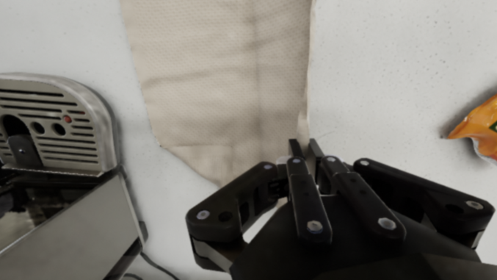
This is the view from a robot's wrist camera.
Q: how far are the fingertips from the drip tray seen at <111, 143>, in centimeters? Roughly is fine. Roughly 30 cm.
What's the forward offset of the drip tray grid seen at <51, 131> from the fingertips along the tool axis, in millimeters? That'd be 124 mm.
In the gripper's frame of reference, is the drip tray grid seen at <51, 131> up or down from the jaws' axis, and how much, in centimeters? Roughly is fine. You'd move 3 cm down.
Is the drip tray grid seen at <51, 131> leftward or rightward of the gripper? I'd say left.
